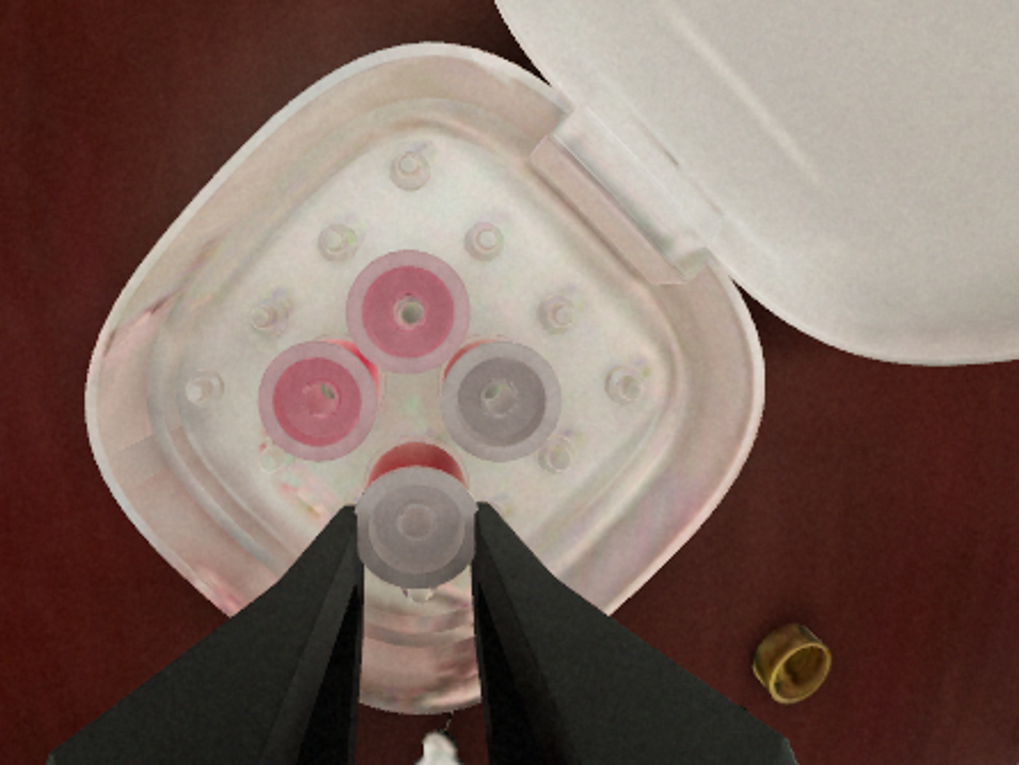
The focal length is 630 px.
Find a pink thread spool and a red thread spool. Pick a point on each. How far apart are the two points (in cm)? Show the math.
Pink thread spool: at (445, 292), depth ≈ 11.7 cm
Red thread spool: at (415, 514), depth ≈ 12.5 cm
Offset across the image ≈ 4.3 cm
Depth offset = 12.5 - 11.7 = 0.8 cm
Total distance = √(offset across the image² + depth offset²) = √(4.3² + 0.8²) = 4.4 cm
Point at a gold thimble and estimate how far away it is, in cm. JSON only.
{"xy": [802, 676], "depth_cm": 15.9}
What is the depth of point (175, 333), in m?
0.13
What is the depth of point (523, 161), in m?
0.13
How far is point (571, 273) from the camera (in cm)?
14.0
